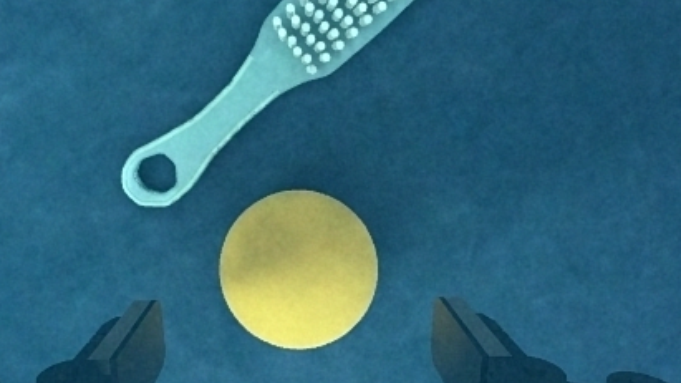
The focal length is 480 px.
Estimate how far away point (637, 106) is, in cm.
21.1
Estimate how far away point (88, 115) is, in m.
0.217
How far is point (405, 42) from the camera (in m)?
0.207
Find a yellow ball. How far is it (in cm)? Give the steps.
Location: (328, 267)
Endpoints: (220, 269), (377, 269)
Size in the image = 377 - 220 = 157 px
Actual size ~ 6.0 cm
Distance from the camera = focal length * actual size / size in the image = 480 * 6.0 / 157 = 18.3 cm
